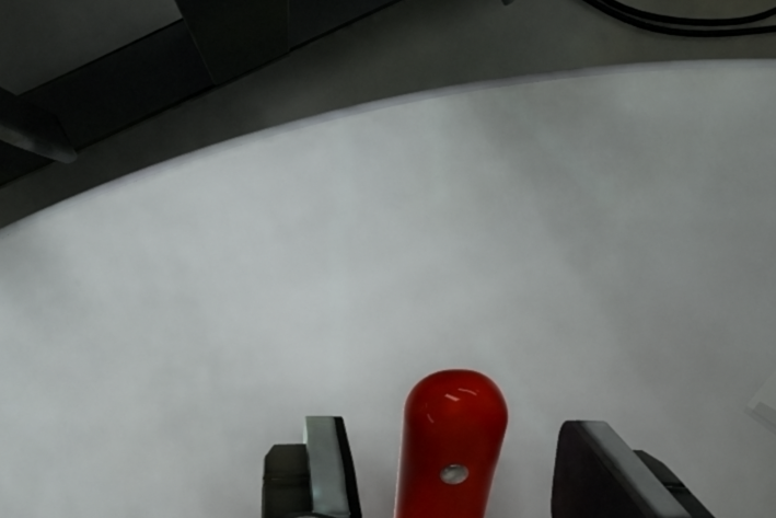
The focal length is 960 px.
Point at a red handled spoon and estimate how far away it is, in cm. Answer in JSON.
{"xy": [441, 442], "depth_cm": 15.8}
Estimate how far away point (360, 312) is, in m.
0.247
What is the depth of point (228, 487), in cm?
25.3
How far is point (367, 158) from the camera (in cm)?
24.3
